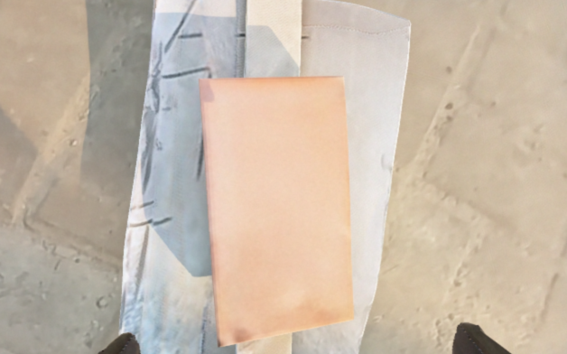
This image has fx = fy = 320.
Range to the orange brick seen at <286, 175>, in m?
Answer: I'd say 0.178 m.
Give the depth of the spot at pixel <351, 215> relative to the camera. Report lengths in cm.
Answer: 25.1 cm, roughly.
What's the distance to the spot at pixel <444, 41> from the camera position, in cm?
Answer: 35.6 cm from the camera.
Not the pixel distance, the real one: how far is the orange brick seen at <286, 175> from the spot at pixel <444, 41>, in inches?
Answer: 11.6 in
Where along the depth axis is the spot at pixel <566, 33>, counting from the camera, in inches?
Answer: About 15.3 in from the camera.
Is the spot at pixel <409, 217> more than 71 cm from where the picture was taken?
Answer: No.
